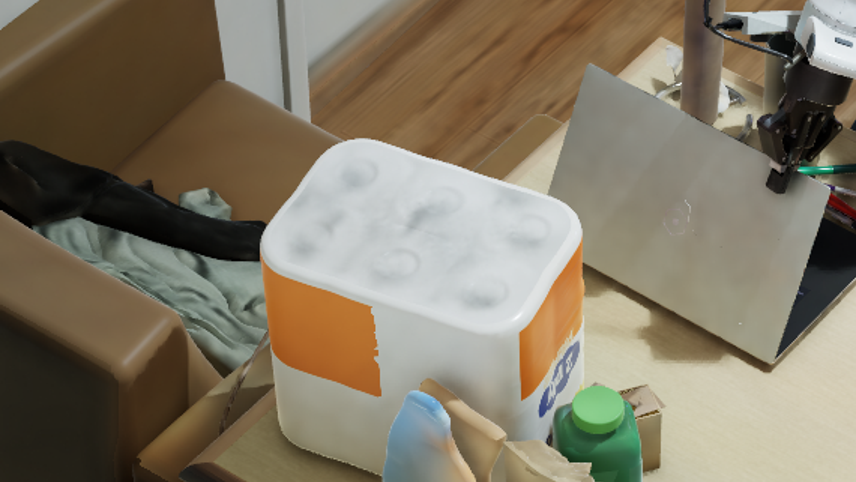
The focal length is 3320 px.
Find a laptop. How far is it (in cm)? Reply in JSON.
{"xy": [714, 222], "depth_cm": 382.2}
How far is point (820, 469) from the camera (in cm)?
371.3
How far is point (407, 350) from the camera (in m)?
3.507
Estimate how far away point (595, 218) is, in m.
3.905
